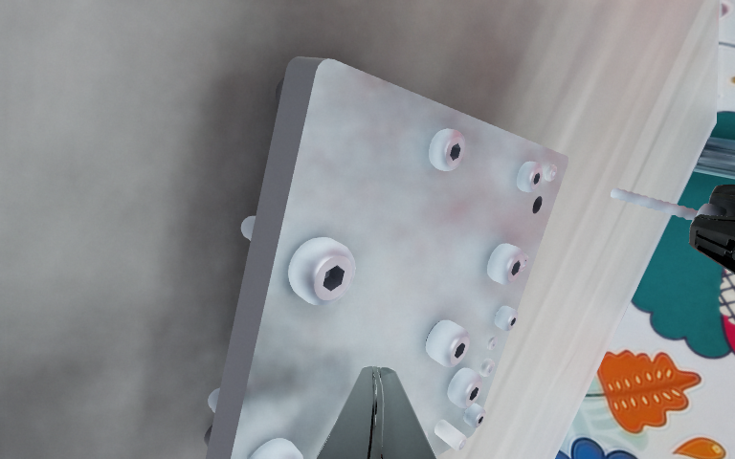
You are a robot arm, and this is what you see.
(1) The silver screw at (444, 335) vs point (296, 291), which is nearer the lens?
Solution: Point (296, 291).
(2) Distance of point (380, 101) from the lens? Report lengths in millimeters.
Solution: Approximately 83mm.
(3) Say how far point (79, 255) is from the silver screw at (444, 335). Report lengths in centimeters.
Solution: Approximately 9.0cm.
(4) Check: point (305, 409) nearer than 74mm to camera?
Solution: No.
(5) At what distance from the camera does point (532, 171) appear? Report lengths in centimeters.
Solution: Approximately 12.5cm.
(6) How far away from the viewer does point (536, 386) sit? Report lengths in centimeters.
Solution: Approximately 34.1cm.
